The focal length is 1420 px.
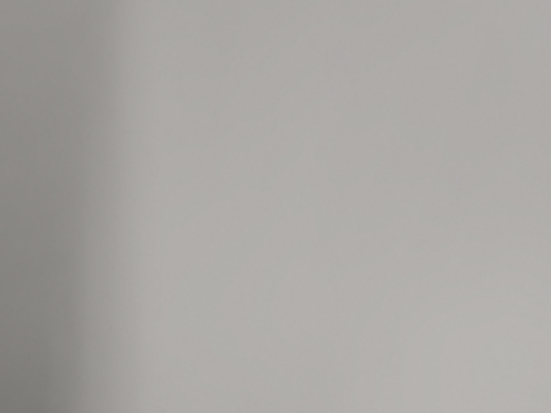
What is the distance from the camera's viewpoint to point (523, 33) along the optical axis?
0.26 metres

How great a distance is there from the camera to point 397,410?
0.24 meters

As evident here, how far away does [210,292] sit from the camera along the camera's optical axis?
20.9 centimetres

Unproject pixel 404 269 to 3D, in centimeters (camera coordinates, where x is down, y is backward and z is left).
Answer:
(1.1, -23.9, -2.2)

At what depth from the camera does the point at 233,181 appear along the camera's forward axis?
21.1cm

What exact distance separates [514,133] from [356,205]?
0.04 m

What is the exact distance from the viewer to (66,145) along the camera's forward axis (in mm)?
190

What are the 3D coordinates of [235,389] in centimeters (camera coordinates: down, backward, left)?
(2.8, -21.3, 0.6)

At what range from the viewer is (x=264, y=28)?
0.21 m

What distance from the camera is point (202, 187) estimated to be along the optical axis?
0.679 feet

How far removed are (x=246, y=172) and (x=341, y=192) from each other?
0.83 inches

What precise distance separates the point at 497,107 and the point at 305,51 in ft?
0.16

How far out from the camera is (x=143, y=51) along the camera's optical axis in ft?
0.65

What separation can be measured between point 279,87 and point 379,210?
0.100 ft

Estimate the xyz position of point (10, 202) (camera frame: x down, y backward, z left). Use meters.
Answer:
(0.000, -0.184, 0.034)

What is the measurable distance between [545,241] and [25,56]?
12.0 centimetres

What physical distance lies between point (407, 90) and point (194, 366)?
0.06m

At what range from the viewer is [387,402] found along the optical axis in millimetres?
238
